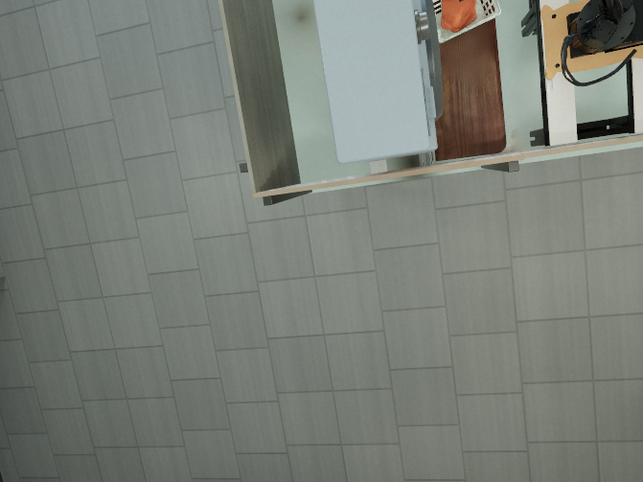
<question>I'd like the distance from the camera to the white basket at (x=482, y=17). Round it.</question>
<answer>~1.0 metres</answer>
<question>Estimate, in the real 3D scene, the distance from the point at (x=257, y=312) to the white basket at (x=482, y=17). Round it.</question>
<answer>~1.7 metres</answer>
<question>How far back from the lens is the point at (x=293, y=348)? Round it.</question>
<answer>~2.2 metres</answer>
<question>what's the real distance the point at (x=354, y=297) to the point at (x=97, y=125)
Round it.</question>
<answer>~1.6 metres</answer>
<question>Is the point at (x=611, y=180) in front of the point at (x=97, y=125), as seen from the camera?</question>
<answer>yes</answer>
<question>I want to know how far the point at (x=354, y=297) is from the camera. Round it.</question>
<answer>~2.1 metres</answer>
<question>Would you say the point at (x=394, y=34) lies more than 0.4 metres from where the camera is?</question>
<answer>yes</answer>
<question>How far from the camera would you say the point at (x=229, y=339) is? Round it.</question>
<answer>~2.3 metres</answer>
